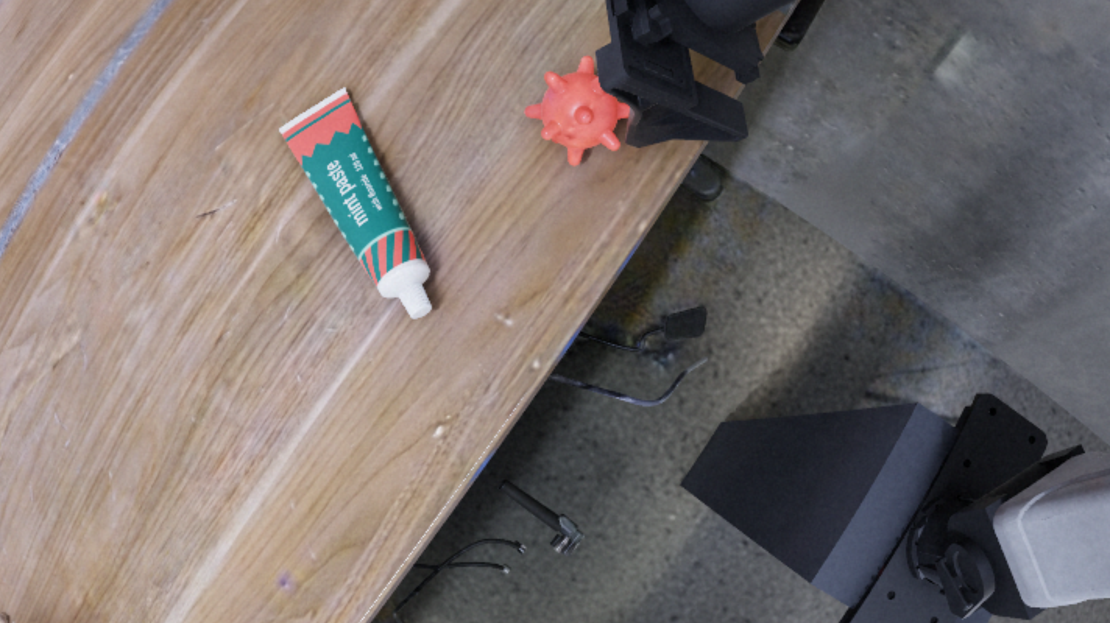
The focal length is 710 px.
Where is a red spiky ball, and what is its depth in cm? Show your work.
Pixel: (579, 106)
Opposite edges: (547, 71), (603, 144)
Size in the image = √((603 - 547)² + (144 - 71)²) = 92 px
True size ≈ 5.9 cm
Distance from the camera = focal length · true size / size in the image = 710 · 5.9 / 92 = 45.5 cm
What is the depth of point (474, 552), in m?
1.26
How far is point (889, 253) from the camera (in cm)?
120.3
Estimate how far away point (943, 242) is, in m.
1.04
